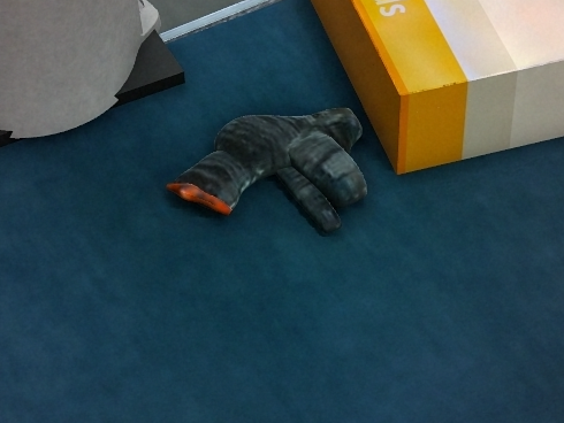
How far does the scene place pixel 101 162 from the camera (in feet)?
4.135

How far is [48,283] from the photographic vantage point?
119.2 cm

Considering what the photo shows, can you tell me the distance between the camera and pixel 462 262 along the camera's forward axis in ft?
3.936

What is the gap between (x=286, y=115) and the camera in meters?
1.288

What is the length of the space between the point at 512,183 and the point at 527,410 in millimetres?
179

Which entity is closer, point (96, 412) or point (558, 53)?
point (96, 412)

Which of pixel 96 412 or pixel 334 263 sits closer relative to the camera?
pixel 96 412

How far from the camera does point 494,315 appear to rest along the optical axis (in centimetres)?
117.1

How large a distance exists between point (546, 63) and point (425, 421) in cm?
24.5

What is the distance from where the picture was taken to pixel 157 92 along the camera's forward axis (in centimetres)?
130.4

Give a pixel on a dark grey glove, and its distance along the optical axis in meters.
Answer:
(261, 150), 1.236 meters

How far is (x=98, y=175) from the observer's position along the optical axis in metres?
1.253

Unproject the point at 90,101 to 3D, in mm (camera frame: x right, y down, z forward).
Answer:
(-123, -71, 1273)

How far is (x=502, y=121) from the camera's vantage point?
48.94 inches

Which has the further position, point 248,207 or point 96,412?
point 248,207

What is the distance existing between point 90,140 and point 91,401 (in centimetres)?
21.1

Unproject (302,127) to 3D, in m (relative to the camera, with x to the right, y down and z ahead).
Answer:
(0.013, -0.053, 1.247)

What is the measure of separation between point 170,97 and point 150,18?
0.065 m
